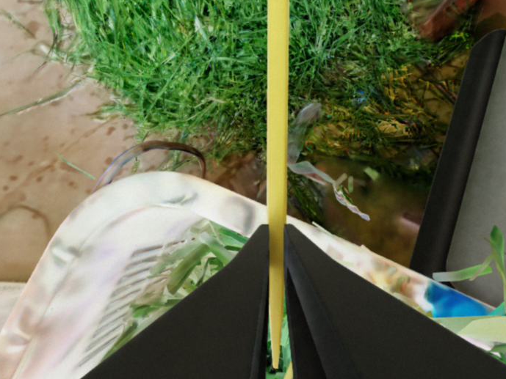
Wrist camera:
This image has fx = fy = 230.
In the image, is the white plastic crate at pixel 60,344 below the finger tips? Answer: Yes.
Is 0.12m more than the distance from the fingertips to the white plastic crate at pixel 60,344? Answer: no
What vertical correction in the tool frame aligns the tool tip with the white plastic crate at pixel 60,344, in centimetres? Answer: It's 10.3cm down.
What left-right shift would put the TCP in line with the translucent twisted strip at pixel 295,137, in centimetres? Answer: I'd say 5.7cm right.
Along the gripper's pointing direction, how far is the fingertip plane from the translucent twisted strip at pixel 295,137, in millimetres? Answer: 405mm from the fingertips.
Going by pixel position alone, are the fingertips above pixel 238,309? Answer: Yes.
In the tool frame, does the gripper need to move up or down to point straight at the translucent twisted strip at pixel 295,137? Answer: It's down.
